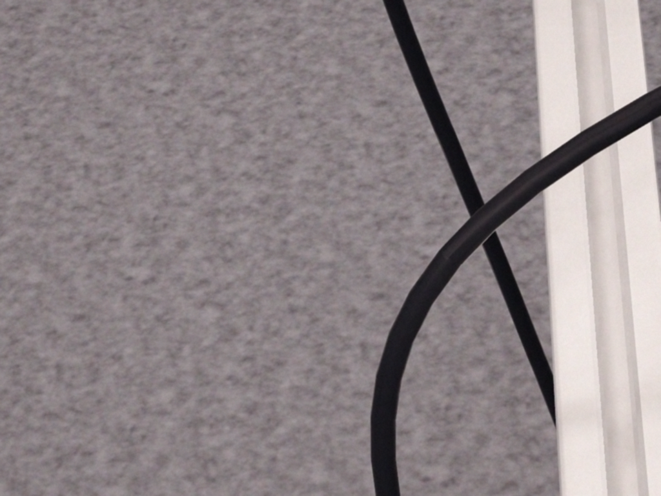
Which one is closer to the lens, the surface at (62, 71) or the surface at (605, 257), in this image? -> The surface at (605, 257)
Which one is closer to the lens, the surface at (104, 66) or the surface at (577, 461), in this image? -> The surface at (577, 461)
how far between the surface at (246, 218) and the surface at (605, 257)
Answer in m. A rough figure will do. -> Around 1.0 meters
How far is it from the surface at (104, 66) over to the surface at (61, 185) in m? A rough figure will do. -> Around 0.1 meters
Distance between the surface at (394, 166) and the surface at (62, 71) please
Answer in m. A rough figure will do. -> Around 0.2 meters
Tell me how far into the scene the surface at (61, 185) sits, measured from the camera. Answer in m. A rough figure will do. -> Around 1.5 meters
